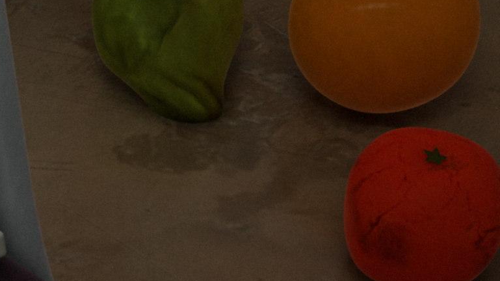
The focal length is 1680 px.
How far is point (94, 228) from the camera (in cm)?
64.6
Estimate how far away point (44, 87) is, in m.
0.723
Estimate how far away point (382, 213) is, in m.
0.598
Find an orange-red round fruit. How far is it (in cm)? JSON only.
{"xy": [416, 224], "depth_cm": 59.5}
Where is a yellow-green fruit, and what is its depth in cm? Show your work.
Location: (147, 6)
Edge pixels: (91, 11), (237, 46)
Apparent size = √((237 - 91)² + (46 - 11)²) = 150 px
True size ≈ 6.4 cm
Distance = focal length × true size / apparent size = 1680 × 6.4 / 150 = 71.7 cm
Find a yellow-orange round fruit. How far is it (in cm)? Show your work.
Location: (426, 13)
Edge pixels: (289, 12), (479, 35)
Apparent size = √((479 - 289)² + (35 - 12)²) = 191 px
True size ≈ 7.8 cm
Distance = focal length × true size / apparent size = 1680 × 7.8 / 191 = 68.6 cm
